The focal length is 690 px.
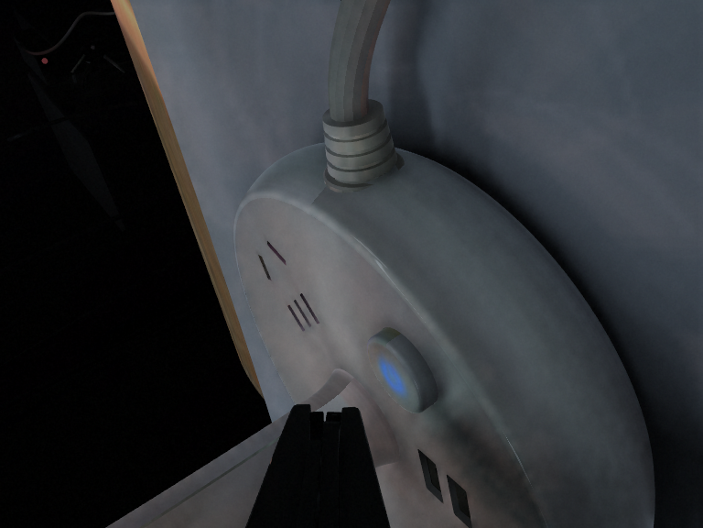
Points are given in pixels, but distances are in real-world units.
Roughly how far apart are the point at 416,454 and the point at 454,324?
4.5cm

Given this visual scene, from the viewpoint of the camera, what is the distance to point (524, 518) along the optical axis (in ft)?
0.37

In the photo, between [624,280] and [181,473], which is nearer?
[624,280]

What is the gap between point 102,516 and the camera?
4.960 feet

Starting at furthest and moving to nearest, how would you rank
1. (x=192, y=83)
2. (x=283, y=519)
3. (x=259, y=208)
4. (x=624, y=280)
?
(x=192, y=83) → (x=259, y=208) → (x=624, y=280) → (x=283, y=519)

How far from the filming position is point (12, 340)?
57.04 inches

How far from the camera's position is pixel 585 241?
0.11 meters

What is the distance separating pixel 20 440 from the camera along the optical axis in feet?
3.99

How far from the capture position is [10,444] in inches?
47.83

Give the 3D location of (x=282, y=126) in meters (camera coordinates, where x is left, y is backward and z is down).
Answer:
(0.019, -0.192, -0.039)

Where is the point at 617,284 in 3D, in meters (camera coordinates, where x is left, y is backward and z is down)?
(-0.044, -0.113, 0.003)

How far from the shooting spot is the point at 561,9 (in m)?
0.10

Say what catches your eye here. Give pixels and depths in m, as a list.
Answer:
- lamp power cord [351,93]: 0.111 m

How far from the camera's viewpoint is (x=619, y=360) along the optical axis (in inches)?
4.60

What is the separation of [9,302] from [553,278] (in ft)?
4.84

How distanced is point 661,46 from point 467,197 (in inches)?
1.61

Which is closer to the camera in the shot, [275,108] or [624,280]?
[624,280]
